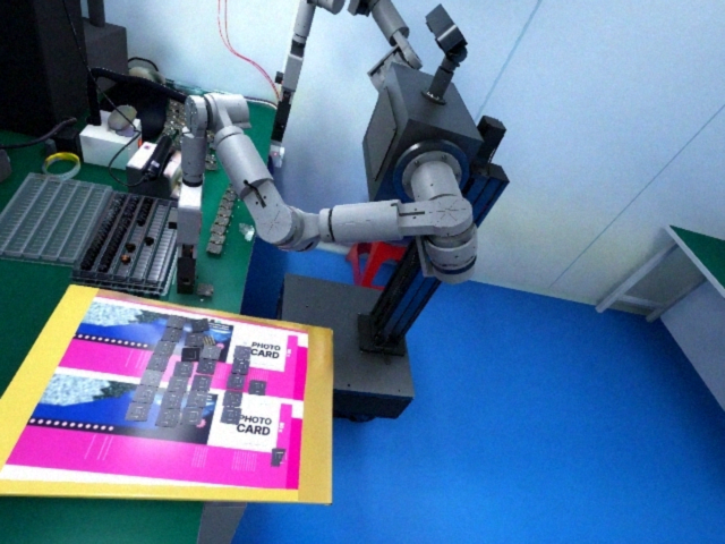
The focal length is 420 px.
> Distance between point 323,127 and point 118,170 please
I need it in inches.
around 38.2 inches
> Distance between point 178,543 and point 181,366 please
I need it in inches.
around 12.9 inches
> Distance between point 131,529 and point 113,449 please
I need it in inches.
around 5.5 inches
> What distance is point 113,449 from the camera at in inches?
around 29.7 inches
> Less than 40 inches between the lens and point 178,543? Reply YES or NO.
YES
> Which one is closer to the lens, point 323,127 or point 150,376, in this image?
point 150,376
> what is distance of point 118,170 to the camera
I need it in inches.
around 52.0 inches
